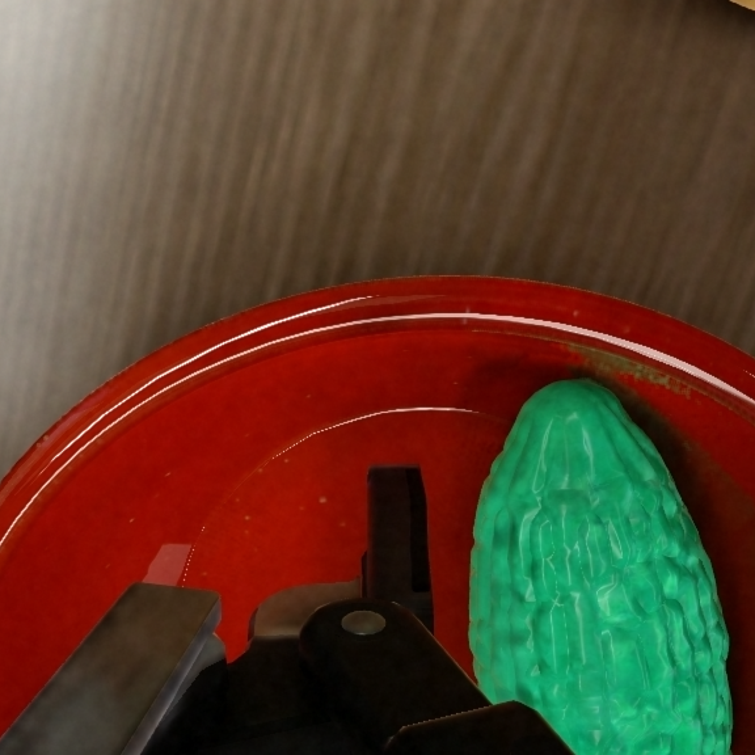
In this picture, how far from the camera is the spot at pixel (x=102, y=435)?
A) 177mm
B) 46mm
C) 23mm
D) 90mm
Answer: A
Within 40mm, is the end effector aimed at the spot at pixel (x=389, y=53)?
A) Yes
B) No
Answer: B
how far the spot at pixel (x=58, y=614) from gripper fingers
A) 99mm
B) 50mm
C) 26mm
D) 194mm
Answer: A
